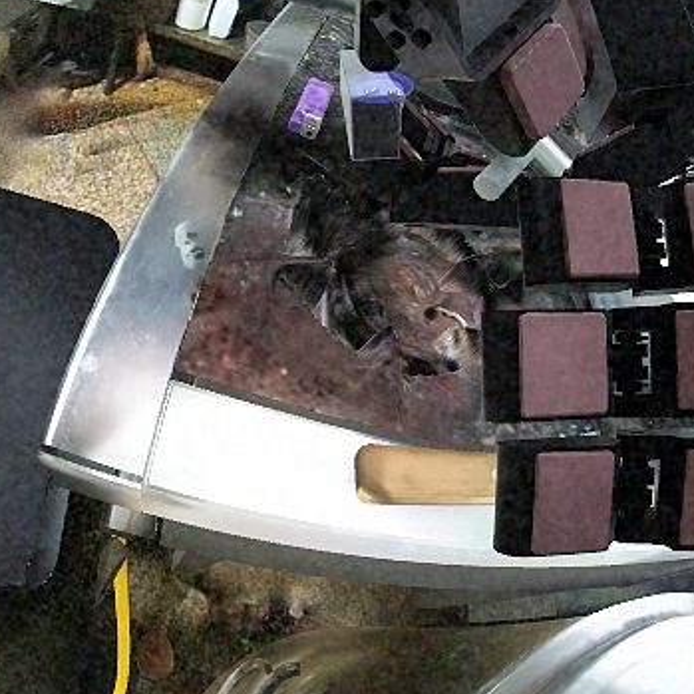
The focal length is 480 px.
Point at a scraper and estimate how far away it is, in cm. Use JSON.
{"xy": [400, 480], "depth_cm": 21.8}
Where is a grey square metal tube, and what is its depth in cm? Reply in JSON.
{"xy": [370, 110], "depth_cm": 18.0}
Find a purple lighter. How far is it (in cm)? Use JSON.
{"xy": [315, 112], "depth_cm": 34.1}
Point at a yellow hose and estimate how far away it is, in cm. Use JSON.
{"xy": [124, 671], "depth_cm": 50.9}
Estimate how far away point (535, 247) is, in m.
0.108
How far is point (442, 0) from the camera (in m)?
0.073
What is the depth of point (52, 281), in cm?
51.2
